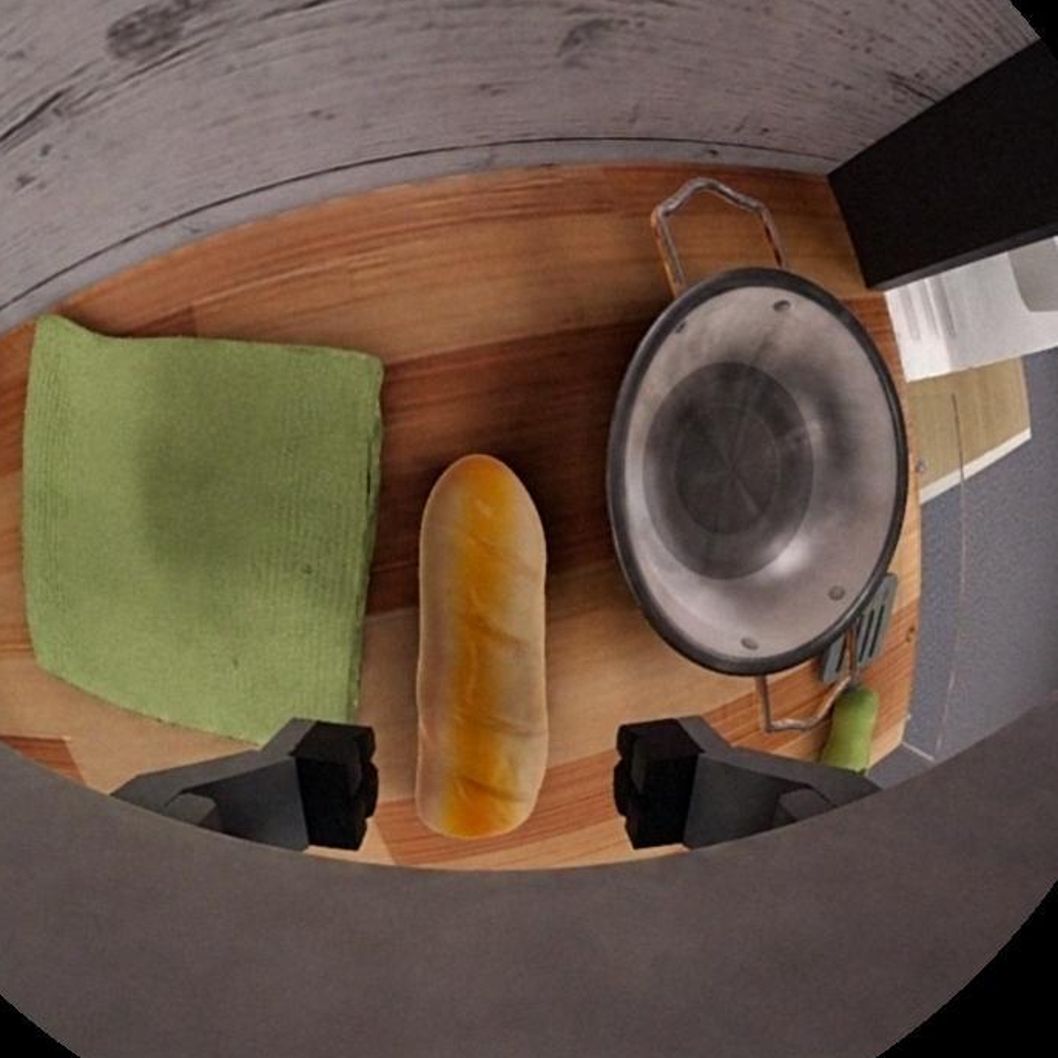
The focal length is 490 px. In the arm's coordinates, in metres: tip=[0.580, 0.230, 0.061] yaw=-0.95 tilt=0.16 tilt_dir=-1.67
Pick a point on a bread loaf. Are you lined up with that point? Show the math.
Bread loaf: at (497, 682)
Going straight down, the gripper lands at: (486, 718)
Offset right in the image: about 0.001 m
Offset up in the image: about 0.009 m
Image right, in the arm's axes = (cos(yaw), sin(yaw)) = (cos(-0.95), sin(-0.95)) = (0.582, -0.813)
Image up, in the arm's axes = (-sin(yaw), cos(yaw)) = (0.813, 0.582)
Move = offset right * image right + offset up * image up = 0.001 * (0.582, -0.813) + 0.009 * (0.813, 0.582) = (0.008, 0.004) m
New position = tip + move = (0.580, 0.230) + (0.008, 0.004) = (0.588, 0.234) m
Distance to move = sqrt(0.008^2 + 0.004^2) = 0.009 m
Lined up (within 0.02 m)? 0.009 < 0.02, so yes
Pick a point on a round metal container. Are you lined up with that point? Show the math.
Round metal container: at (702, 446)
Going straight down, the gripper lands at: (486, 718)
Offset right in the image: about 0.063 m
Offset up in the image: about 0.057 m
Image right, in the arm's axes = (cos(yaw), sin(yaw)) = (cos(-0.95), sin(-0.95)) = (0.582, -0.813)
Image up, in the arm's axes = (-sin(yaw), cos(yaw)) = (0.813, 0.582)
Move = offset right * image right + offset up * image up = 0.063 * (0.582, -0.813) + 0.057 * (0.813, 0.582) = (0.083, -0.018) m
New position = tip + move = (0.580, 0.230) + (0.083, -0.018) = (0.663, 0.212) m
Distance to move = sqrt(0.083^2 + (-0.018)^2) = 0.085 m
Lined up (within 0.02 m)? 0.085 >= 0.02, so no
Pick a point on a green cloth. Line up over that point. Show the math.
Green cloth: at (182, 540)
Going straight down, the gripper lands at: (486, 718)
Offset right in the image: about -0.075 m
Offset up in the image: about 0.035 m
Image right, in the arm's axes = (cos(yaw), sin(yaw)) = (cos(-0.95), sin(-0.95)) = (0.582, -0.813)
Image up, in the arm's axes = (-sin(yaw), cos(yaw)) = (0.813, 0.582)
Move = offset right * image right + offset up * image up = -0.075 * (0.582, -0.813) + 0.035 * (0.813, 0.582) = (-0.015, 0.081) m
New position = tip + move = (0.580, 0.230) + (-0.015, 0.081) = (0.565, 0.311) m
Distance to move = sqrt((-0.015)^2 + 0.081^2) = 0.082 m
Lined up already (within 0.02 m)? 0.082 >= 0.02, so no
